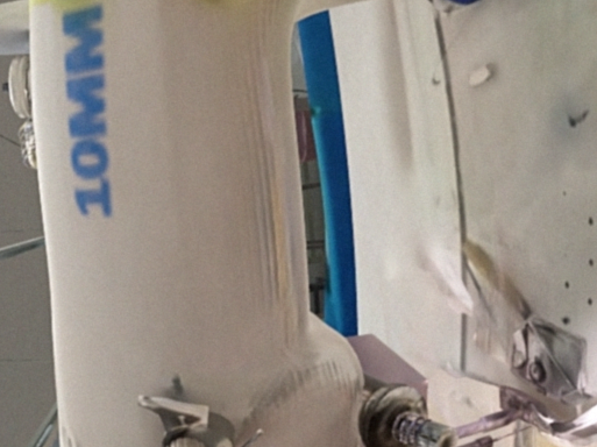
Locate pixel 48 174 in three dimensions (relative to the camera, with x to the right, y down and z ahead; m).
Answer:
(-0.078, -0.014, 0.143)

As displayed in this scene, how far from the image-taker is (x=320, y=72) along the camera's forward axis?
0.755 m

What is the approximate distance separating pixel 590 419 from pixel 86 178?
227 millimetres

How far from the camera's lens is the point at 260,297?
0.514 feet

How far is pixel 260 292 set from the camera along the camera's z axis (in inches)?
6.16

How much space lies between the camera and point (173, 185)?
0.464ft

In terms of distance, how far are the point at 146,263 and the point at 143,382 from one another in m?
0.039

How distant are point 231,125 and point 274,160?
18mm

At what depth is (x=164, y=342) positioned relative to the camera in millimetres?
146

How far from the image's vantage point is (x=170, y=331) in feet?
0.480

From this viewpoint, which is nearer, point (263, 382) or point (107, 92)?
point (107, 92)

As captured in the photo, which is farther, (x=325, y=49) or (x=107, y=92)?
(x=325, y=49)

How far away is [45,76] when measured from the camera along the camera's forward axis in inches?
5.42

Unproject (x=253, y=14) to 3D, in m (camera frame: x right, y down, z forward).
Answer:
(-0.013, -0.065, 0.148)

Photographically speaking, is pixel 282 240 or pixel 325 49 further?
pixel 325 49

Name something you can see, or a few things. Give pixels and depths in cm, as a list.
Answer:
- metal plate (534, 349): 26.0 cm

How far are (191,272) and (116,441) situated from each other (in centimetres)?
6.5

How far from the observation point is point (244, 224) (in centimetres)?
15.1
